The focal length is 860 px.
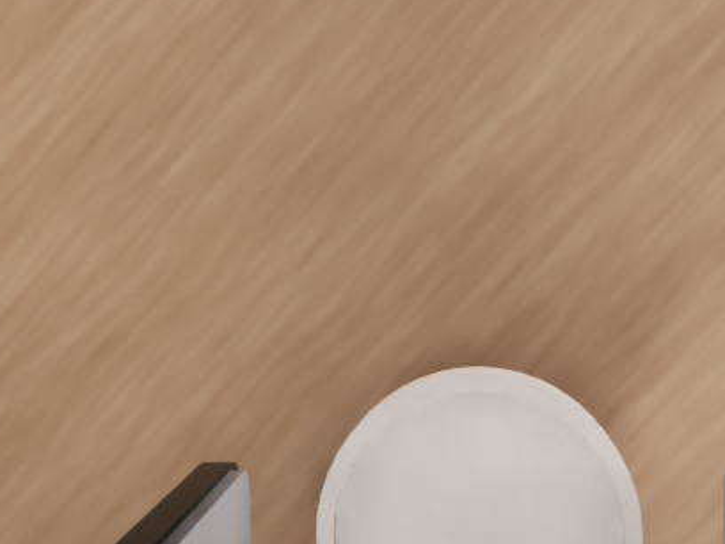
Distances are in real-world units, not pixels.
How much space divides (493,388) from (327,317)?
0.06 meters

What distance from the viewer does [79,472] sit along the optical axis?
21.2cm

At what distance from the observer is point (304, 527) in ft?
0.67

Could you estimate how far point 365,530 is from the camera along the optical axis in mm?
152

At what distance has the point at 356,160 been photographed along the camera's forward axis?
20.1cm

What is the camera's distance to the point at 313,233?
0.20 m

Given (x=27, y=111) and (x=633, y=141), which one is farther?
(x=27, y=111)

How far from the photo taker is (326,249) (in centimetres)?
20.2

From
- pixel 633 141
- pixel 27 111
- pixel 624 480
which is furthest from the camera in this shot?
pixel 27 111

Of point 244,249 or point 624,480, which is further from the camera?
point 244,249

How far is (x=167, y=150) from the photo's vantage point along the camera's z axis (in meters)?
0.21

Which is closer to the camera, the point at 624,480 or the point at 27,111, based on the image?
the point at 624,480

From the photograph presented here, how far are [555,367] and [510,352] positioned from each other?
1.1 centimetres

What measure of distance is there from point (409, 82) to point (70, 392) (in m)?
0.11

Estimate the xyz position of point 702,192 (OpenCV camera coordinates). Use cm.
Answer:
(7.7, -1.8, 18.9)

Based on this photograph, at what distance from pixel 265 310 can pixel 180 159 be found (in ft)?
0.13

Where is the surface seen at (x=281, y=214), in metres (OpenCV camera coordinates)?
(-0.018, -0.013, 0.204)

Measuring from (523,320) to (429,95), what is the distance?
5.6cm

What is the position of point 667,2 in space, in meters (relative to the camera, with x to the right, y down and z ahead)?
(0.069, -0.061, 0.190)

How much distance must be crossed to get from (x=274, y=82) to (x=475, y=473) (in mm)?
104

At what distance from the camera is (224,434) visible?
20.6 centimetres

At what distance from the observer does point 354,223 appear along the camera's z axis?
0.20 metres

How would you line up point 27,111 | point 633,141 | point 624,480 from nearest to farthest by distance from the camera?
point 624,480, point 633,141, point 27,111
